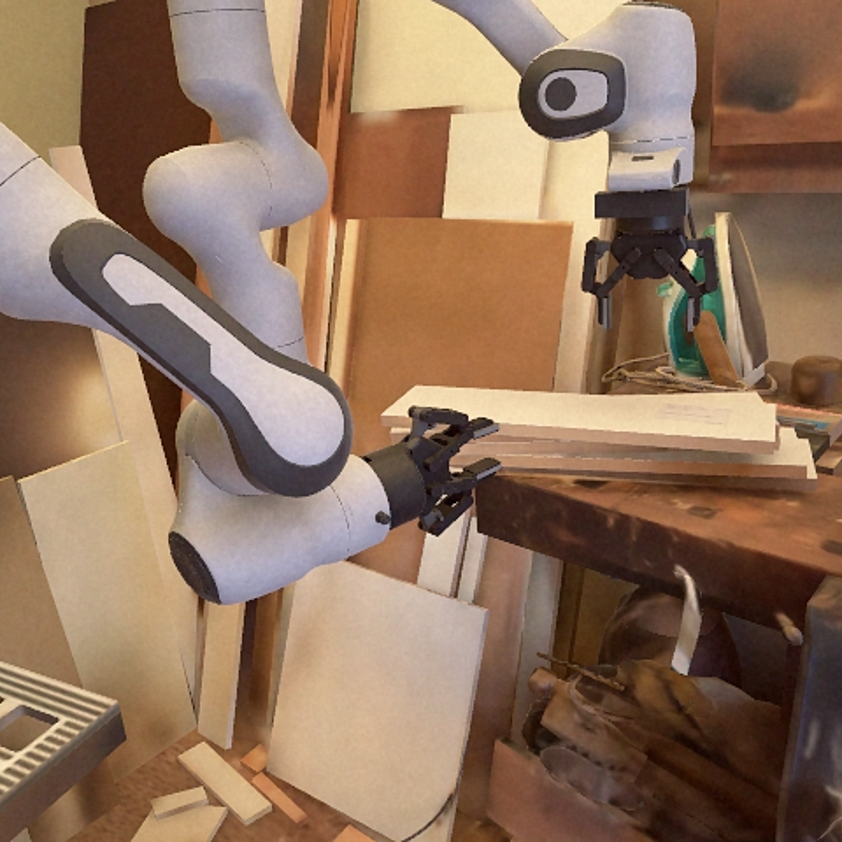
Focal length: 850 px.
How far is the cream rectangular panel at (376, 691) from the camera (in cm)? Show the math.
Real size ≈ 45.5 cm
Opposite edges: (354, 819), (396, 577)
Apparent size = √((396 - 354)² + (819 - 577)²) = 246 px
Depth = focal length × real size / apparent size = 850 × 45.5 / 246 = 157.2 cm
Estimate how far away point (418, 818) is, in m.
1.497
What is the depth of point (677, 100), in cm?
85.8
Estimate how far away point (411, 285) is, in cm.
159.7
